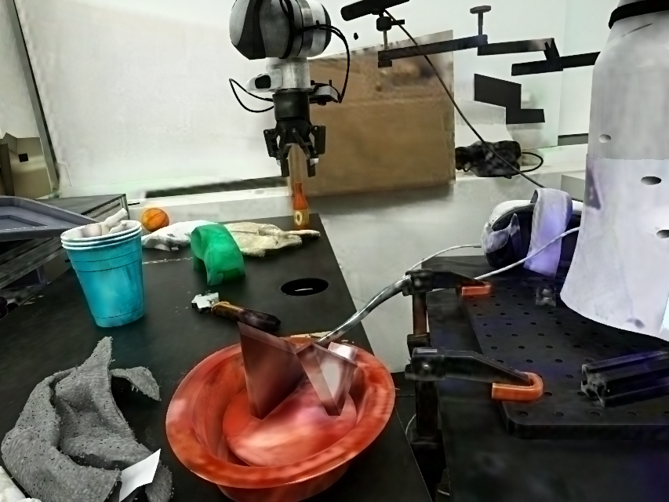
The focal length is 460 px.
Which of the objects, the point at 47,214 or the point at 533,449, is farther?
the point at 47,214

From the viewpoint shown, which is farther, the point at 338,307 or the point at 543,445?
the point at 338,307

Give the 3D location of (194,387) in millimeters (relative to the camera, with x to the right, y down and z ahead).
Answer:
(-109, 106, 361)

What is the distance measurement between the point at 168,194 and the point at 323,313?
1.187 meters

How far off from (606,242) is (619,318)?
0.215ft

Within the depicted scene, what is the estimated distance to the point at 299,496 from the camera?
30.7 centimetres

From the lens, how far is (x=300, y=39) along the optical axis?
813 mm

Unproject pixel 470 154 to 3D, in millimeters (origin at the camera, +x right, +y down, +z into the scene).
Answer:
(448, -318, 1505)

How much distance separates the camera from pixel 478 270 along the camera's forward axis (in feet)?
2.253

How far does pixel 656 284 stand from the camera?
0.365m

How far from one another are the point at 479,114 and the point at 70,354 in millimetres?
1478

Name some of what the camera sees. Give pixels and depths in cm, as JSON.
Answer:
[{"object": "grey towel", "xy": [65, 432], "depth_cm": 38.5}, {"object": "toy sauce bottle", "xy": [301, 216], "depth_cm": 101.6}, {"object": "beige towel", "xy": [277, 241], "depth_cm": 90.9}, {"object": "clamp", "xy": [477, 369], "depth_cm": 37.0}, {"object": "reddish-brown triangular shard", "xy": [280, 358], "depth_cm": 36.5}]

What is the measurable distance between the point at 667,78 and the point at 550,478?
29.8cm

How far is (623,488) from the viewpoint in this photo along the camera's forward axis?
28.6 centimetres

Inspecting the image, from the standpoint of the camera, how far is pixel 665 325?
364 mm

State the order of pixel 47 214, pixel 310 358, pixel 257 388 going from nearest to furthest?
pixel 310 358, pixel 257 388, pixel 47 214

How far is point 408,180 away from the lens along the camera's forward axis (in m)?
1.441

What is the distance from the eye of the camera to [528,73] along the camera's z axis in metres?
0.859
